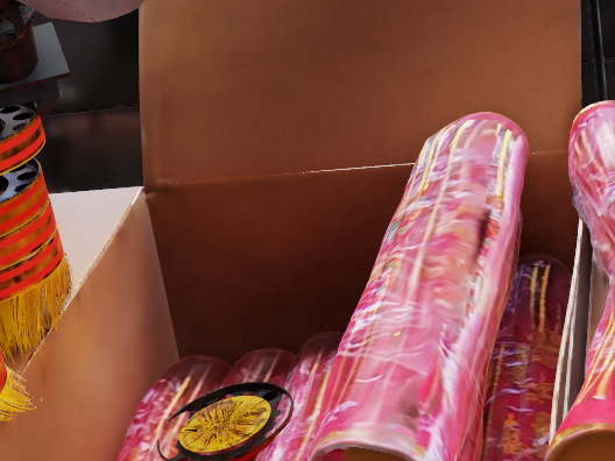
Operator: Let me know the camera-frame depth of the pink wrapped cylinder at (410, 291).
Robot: Approximately 1.32m.
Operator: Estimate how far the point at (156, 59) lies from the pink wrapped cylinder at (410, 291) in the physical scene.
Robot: Approximately 0.67m.
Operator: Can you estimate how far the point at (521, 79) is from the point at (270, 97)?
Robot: Approximately 0.31m.
